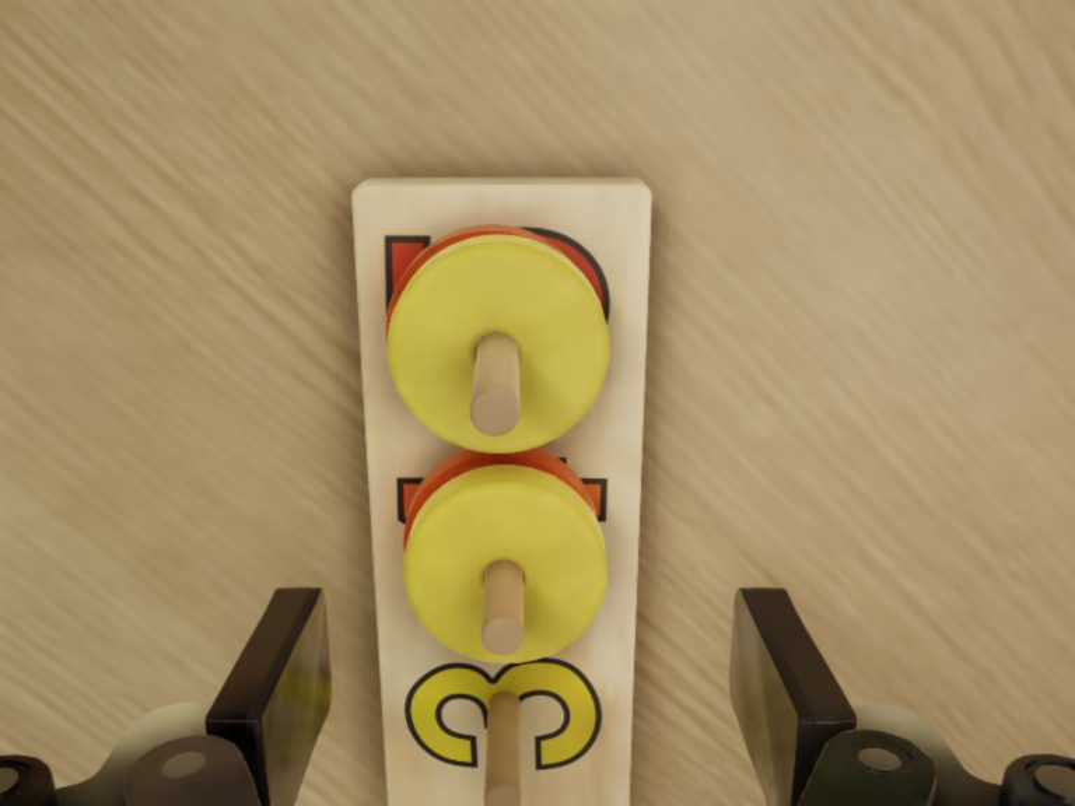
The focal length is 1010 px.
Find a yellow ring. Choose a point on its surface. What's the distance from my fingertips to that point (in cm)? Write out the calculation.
Where the fingertips would meet: at (530, 614), depth: about 16.7 cm
Yellow ring: at (487, 526), depth: about 17.7 cm
Forward = object depth - fingertip depth = 17.7 - 16.7 = 1.0 cm
Right of the fingertips: about -0.8 cm
Down from the fingertips: about -1.3 cm
Total distance = sqrt(forward^2 + right^2 + down^2) = sqrt(1.0^2 + (-0.8)^2 + (-1.3)^2) = 1.8 cm
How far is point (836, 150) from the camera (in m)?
0.190
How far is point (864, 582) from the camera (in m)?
0.219
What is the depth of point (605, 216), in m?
0.180
